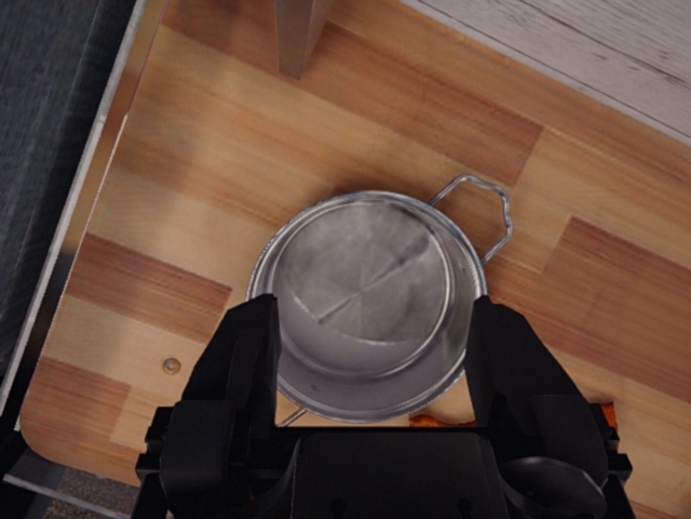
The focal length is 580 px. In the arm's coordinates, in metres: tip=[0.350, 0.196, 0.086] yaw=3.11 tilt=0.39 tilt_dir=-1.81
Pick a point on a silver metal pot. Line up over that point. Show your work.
Silver metal pot: at (364, 344)
Spot straight below the gripper: (341, 244)
Gap right in the image ≈ 0.011 m
Gap up in the image ≈ -0.048 m
Image right, in the arm's axes = (cos(yaw), sin(yaw)) = (cos(3.11), sin(3.11)) = (-1.000, 0.032)
Image up, in the arm's axes = (-sin(yaw), cos(yaw)) = (-0.032, -1.000)
Move = gap right × image right + gap up × image up = 0.011 × (-1.000, 0.032) + (-0.048) × (-0.032, -1.000) = (-0.009, 0.048) m
Goal = tip + move = (0.350, 0.196) + (-0.009, 0.048) = (0.341, 0.244) m
Length of the move = √((-0.009)² + 0.048²) = 0.049 m
Already lined up (within 0.02 m)? 0.049 ≥ 0.02, so no
